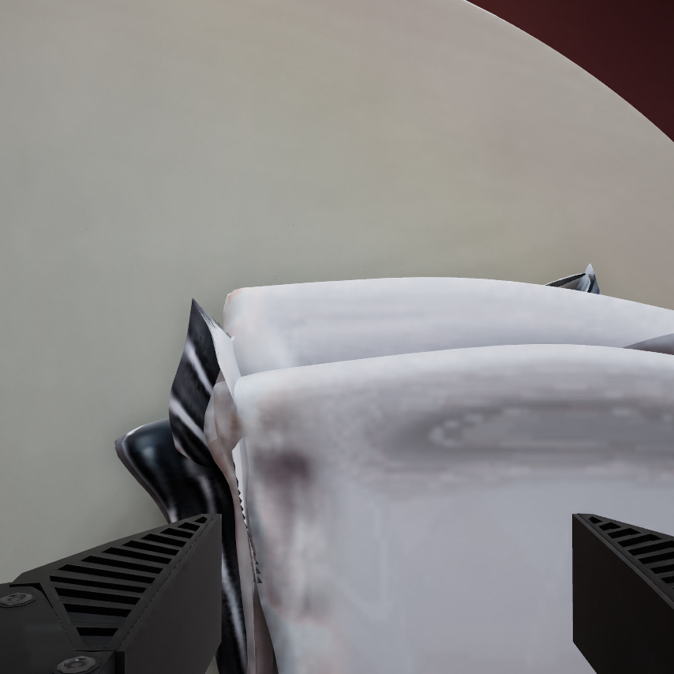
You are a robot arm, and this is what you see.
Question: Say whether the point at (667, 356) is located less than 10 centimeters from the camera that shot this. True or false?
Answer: False

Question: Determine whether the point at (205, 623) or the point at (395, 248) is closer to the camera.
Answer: The point at (205, 623)

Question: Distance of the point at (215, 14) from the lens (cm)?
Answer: 36.1 centimeters

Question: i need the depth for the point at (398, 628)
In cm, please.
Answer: 26.5 centimeters

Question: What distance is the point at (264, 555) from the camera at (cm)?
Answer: 26.0 centimeters

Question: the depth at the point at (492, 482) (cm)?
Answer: 27.2 centimeters

